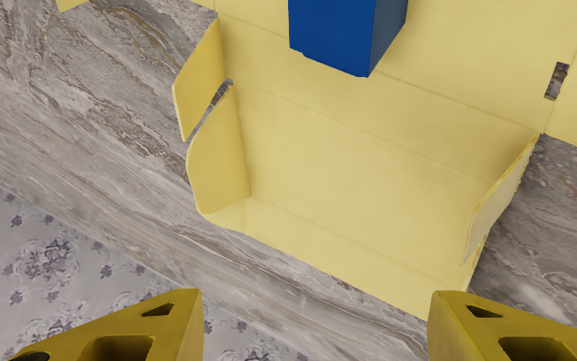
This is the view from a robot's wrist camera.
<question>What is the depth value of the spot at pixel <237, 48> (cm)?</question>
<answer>32.6 cm</answer>
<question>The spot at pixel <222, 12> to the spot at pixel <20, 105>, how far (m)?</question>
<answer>0.266 m</answer>
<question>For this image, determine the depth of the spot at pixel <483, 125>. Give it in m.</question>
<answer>0.281 m</answer>
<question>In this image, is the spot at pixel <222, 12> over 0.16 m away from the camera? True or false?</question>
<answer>True</answer>
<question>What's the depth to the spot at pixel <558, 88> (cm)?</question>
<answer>25.2 cm</answer>
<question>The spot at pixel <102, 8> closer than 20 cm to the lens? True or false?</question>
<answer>False</answer>
